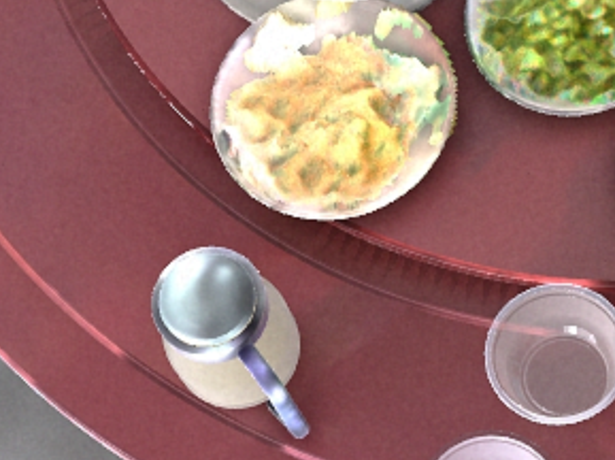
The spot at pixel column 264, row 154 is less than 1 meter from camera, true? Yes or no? No.
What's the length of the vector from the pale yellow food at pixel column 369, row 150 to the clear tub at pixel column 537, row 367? 0.23 meters.
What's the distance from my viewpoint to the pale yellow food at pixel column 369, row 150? 2.25 meters.
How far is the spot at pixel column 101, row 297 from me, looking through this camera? 2.29 meters.
